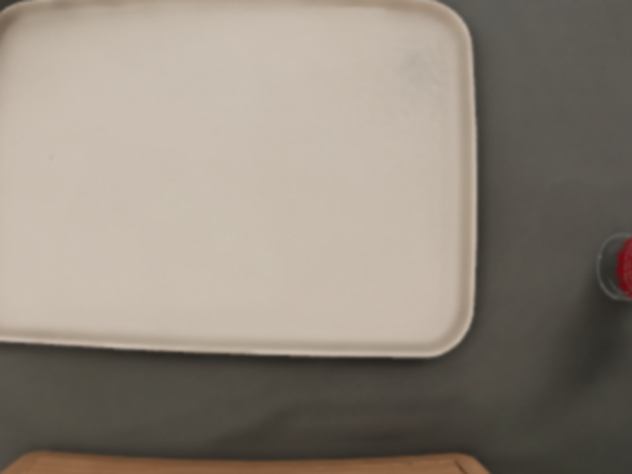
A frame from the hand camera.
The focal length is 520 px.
| camera depth of the tray at pixel x=290, y=145 (cm) | 36.4 |
| depth at the point at x=487, y=422 (cm) | 37.1 |
| the point at x=15, y=420 depth value (cm) | 33.9 |
| depth of the point at x=152, y=67 (cm) | 35.8 |
| depth at the point at x=38, y=251 (cm) | 34.5 |
| the point at x=90, y=410 depth (cm) | 34.6 |
| depth at the point at x=370, y=105 (cm) | 37.1 |
| the point at x=569, y=247 depth (from camera) (cm) | 38.4 |
